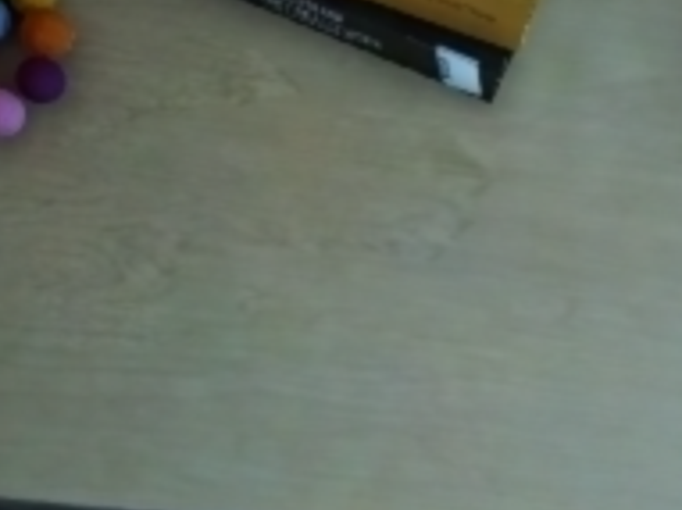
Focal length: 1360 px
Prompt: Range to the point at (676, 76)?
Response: 84.5 cm

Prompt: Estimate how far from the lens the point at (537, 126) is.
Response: 81.9 cm

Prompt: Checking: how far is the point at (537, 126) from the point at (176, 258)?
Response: 22.9 cm

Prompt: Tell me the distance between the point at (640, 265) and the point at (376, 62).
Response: 20.2 cm

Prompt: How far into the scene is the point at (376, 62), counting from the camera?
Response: 83.2 cm

